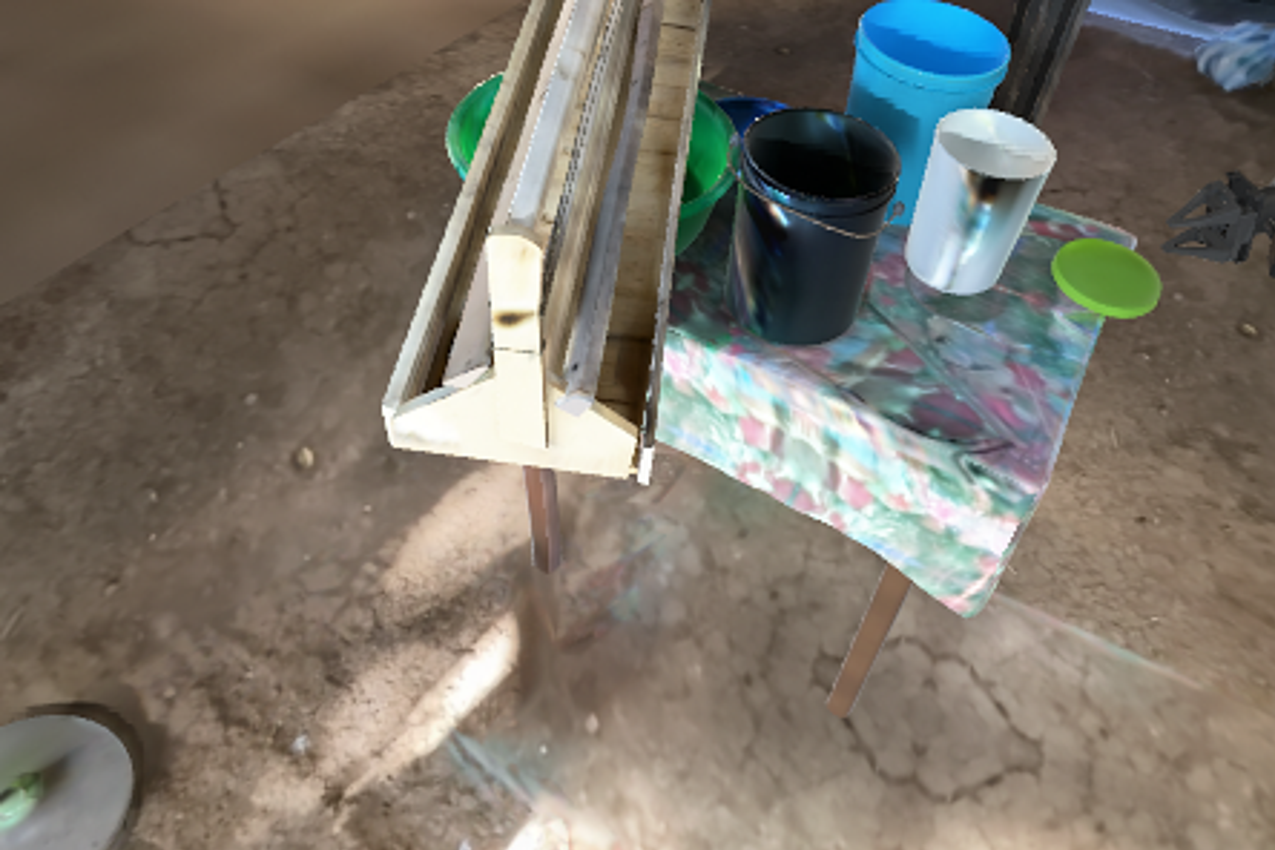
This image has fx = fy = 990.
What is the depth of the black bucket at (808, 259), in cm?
104.9
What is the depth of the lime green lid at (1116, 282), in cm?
120.4
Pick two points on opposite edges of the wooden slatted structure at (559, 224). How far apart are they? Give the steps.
Actual size: about 21.4 cm
Edges: (454, 210), (674, 241)
Size in pixels = sqrt((674 - 454)^2 + (241 - 210)^2) = 222 px
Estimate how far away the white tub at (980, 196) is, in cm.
110.6
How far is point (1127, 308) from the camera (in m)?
1.198
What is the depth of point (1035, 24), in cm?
159.6
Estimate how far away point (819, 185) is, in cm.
112.1
